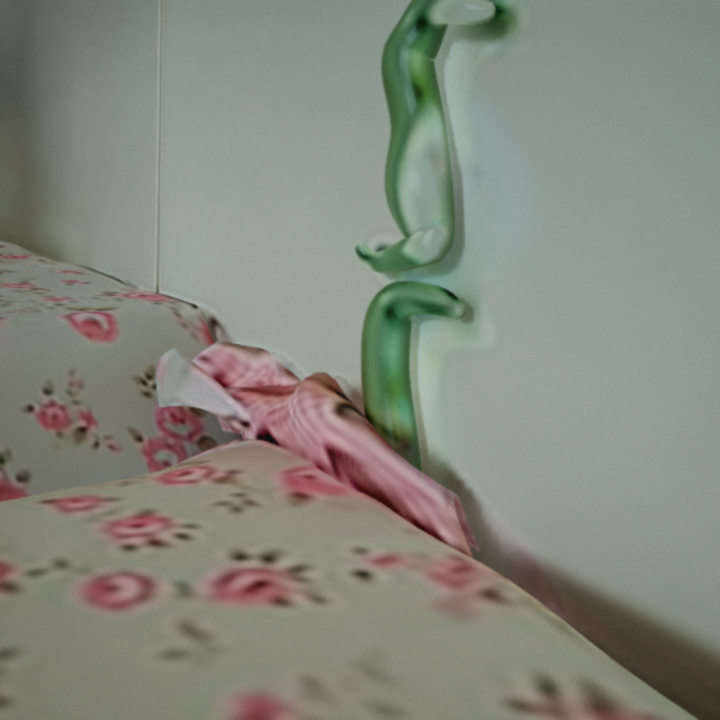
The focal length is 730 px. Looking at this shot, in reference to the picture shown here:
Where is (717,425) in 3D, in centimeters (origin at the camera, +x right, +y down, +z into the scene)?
(9.3, 1.7, 18.9)

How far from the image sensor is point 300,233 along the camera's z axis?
31.3 cm

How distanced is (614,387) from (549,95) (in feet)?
0.29

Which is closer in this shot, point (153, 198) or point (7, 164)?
point (153, 198)

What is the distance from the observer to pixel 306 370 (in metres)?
0.32

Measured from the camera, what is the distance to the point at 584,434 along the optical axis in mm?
218

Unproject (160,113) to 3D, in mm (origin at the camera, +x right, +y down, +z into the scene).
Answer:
(-111, -137, 403)

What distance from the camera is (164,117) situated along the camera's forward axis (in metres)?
0.39

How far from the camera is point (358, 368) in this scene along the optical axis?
0.29 meters

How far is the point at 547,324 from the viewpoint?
0.22m

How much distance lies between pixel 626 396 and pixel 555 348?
0.03m

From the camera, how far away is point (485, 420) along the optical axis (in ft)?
0.81

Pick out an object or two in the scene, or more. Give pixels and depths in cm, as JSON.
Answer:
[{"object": "pink checked cloth", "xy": [241, 370], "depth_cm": 33.7}]

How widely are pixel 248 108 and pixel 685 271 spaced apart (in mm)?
218

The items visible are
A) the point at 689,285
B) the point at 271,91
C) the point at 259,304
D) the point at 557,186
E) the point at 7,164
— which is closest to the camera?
the point at 689,285

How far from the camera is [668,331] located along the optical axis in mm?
196

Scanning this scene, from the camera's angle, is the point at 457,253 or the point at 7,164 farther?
the point at 7,164

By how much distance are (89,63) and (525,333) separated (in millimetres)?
368
